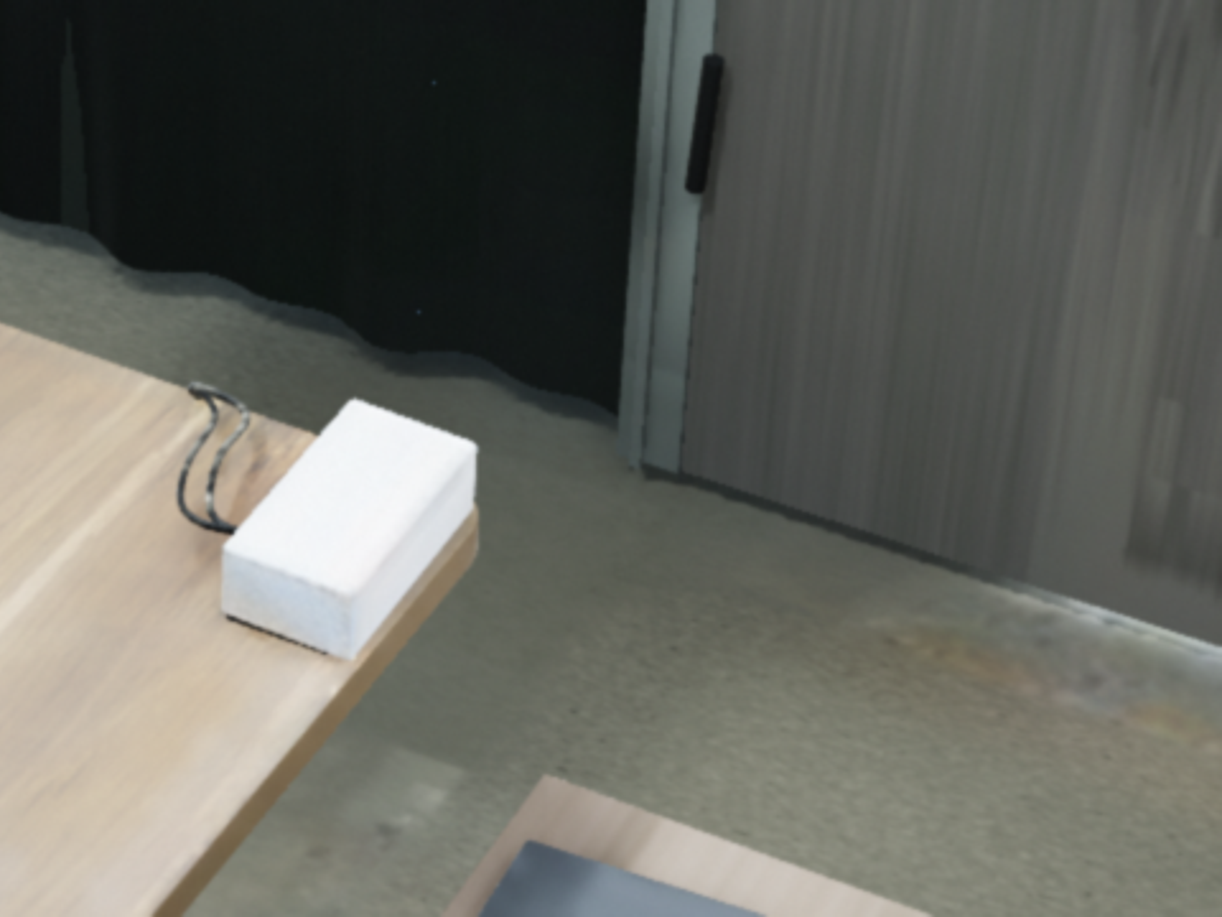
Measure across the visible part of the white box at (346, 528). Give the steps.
Physical span ≈ 13.8 cm
Edge pixels: (178, 508), (447, 541)
Span in pixels = √((447 - 178)² + (541 - 508)²) = 271 px
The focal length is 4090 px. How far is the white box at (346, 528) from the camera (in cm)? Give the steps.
Depth = focal length · physical span / span in pixels = 4090 · 13.8 / 271 = 208.3 cm
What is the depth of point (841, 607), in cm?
345.4
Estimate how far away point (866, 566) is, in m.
3.50
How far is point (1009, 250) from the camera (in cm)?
326.8
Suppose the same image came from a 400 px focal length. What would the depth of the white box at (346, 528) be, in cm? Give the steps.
Depth = focal length · physical span / span in pixels = 400 · 13.8 / 271 = 20.4 cm
